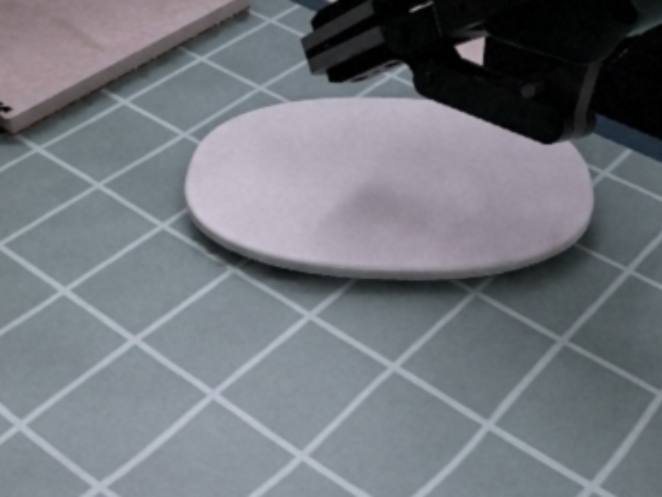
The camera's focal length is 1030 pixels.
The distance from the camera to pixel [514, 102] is 0.328 meters.
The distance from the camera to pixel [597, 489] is 0.312 meters.
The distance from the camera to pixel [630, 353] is 0.353 meters.
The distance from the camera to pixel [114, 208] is 0.417 meters.
